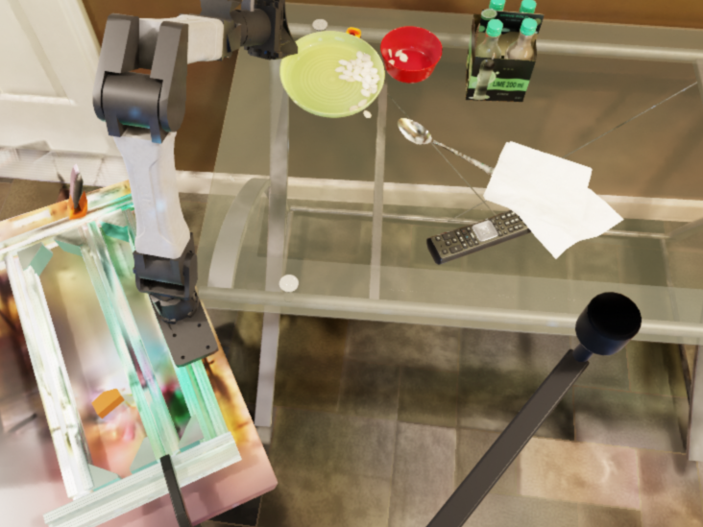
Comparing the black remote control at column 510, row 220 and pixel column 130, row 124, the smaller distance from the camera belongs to pixel column 130, row 124.
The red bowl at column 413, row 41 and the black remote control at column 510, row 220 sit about 0.45 m from each other.
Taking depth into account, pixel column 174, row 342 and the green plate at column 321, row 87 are 0.51 m apart.
